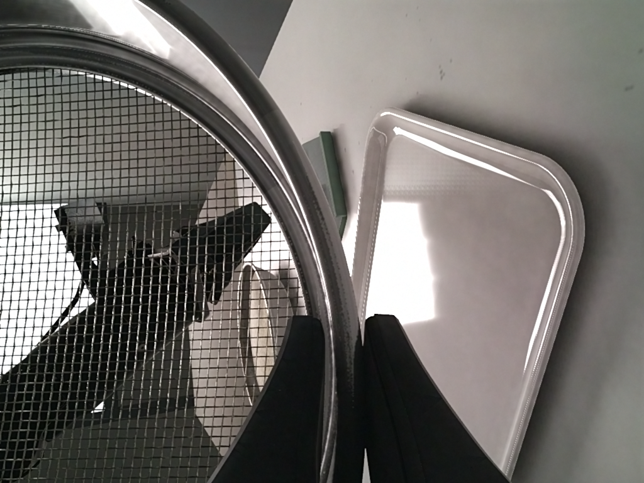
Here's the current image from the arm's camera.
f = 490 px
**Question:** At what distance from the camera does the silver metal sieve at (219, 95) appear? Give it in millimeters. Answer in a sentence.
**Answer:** The silver metal sieve at (219, 95) lies at roughly 129 mm from the camera.

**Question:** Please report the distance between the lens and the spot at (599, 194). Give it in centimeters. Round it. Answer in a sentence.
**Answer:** The distance from the camera to the spot at (599, 194) is 19 cm.

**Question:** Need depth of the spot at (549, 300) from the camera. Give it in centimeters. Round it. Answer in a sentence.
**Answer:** The distance from the camera to the spot at (549, 300) is 21 cm.

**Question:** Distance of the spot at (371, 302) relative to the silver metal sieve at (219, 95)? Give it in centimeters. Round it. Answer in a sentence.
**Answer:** The spot at (371, 302) lies at a distance from the silver metal sieve at (219, 95) of about 27 cm.

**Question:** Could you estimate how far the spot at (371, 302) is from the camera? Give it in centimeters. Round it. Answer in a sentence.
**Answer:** The spot at (371, 302) has a depth from the camera of 38 cm.

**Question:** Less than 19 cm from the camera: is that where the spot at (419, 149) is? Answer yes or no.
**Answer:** no

